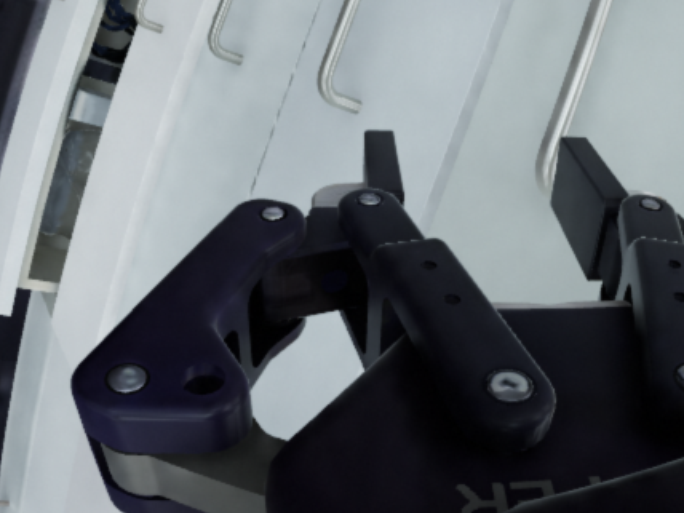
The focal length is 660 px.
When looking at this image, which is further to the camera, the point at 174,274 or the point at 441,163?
the point at 441,163

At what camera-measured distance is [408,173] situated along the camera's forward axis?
30.6cm

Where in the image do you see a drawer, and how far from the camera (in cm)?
(189, 176), 47.8 cm

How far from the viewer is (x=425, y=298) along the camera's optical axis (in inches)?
3.61

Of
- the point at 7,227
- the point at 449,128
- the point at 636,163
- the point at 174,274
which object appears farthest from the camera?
the point at 7,227

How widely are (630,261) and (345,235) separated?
0.169 feet

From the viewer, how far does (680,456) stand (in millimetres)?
74

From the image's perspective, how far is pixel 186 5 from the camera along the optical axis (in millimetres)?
507

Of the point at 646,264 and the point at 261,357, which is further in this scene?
the point at 261,357

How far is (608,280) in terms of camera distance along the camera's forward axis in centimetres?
13.5

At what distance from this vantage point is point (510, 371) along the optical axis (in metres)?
0.08

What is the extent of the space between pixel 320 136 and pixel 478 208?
0.393 feet

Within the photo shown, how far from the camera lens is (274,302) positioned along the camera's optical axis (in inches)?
4.91

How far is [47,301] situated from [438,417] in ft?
2.45

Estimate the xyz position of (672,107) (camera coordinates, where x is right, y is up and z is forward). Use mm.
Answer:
(119, 51, 212)

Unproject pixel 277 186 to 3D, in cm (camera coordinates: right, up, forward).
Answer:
(-3.8, 4.1, 38.7)

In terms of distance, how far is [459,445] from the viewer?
0.255ft

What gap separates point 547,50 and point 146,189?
0.37m
